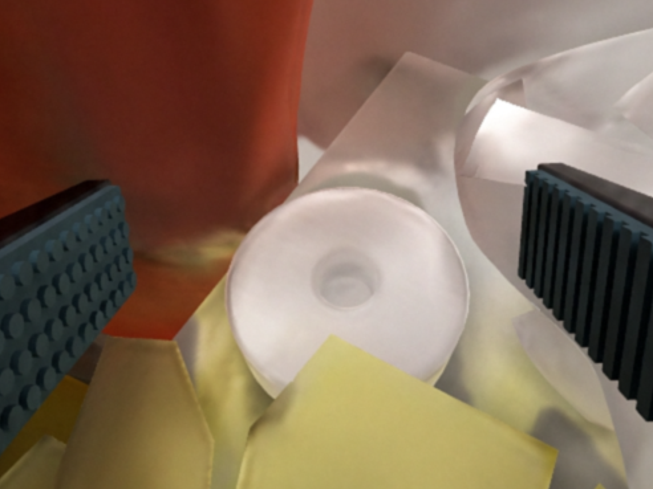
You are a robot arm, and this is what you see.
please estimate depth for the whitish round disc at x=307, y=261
13.3 centimeters.
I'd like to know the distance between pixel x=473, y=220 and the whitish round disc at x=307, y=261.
4.2 centimeters.
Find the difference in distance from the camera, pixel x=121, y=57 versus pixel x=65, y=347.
3.1 centimeters.
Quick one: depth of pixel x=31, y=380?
7.1 centimeters.
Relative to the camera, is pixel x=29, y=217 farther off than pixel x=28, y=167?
No.
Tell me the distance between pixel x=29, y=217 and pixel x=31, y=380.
2.3 centimeters.
